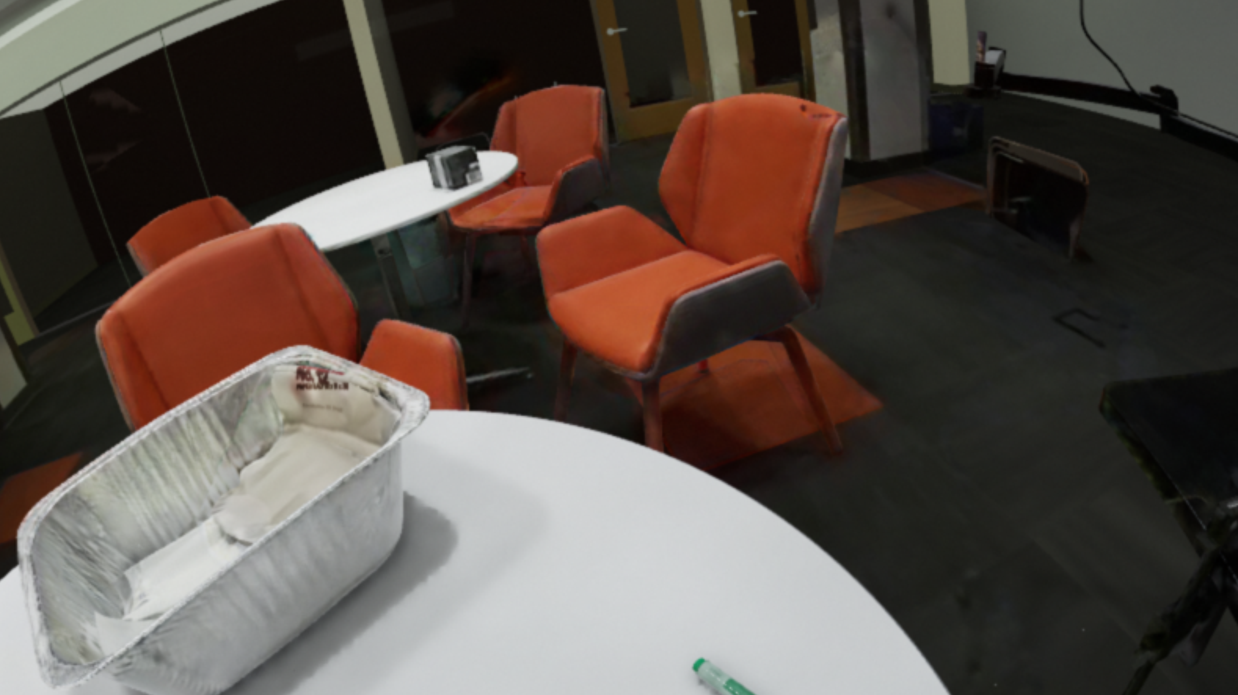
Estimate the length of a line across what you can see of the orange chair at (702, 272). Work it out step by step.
True size ≈ 67.0 cm
Edge pixels: (539, 269), (826, 276)
Apparent size = √((826 − 539)² + (276 − 269)²) = 287 px
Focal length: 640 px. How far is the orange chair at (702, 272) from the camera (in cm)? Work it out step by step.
Distance = focal length × true size ÷ apparent size = 640 × 67.0 ÷ 287 = 149.4 cm
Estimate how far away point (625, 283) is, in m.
1.474
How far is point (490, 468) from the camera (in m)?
0.515
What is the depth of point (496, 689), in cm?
33.0
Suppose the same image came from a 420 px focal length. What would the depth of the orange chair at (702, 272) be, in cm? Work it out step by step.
Distance = focal length × true size ÷ apparent size = 420 × 67.0 ÷ 287 = 98.0 cm
